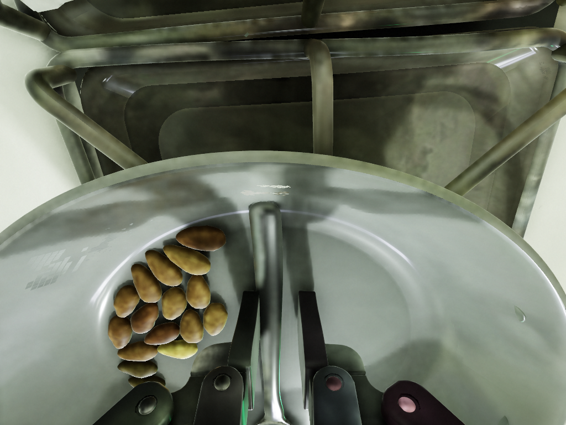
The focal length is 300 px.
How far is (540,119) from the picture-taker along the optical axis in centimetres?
10.5

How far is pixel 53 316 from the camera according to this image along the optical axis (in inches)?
4.26

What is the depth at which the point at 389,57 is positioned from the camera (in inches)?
5.07

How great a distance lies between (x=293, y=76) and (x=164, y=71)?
0.06m

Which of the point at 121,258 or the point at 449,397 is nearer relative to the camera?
the point at 121,258

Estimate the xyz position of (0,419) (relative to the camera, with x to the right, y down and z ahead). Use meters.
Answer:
(-0.101, 0.074, 0.107)

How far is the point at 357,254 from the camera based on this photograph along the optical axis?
0.12 meters

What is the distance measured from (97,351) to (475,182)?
17.2 centimetres

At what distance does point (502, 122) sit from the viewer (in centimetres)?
14.8

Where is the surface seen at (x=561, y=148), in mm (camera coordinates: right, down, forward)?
(138, -32, 148)

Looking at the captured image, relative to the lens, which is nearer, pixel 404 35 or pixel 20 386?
pixel 20 386

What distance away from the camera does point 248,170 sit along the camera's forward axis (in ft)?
0.22

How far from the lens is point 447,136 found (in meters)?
0.16

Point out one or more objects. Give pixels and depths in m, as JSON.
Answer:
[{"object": "almond", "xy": [130, 299], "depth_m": 0.120}, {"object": "metal utensil", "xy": [266, 214], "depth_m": 0.103}, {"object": "grate", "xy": [395, 17], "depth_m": 0.119}]

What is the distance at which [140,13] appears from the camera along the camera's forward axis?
0.429 feet

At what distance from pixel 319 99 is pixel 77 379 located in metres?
0.15

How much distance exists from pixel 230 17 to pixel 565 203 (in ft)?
0.64

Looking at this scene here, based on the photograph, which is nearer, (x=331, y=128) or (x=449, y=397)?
(x=331, y=128)
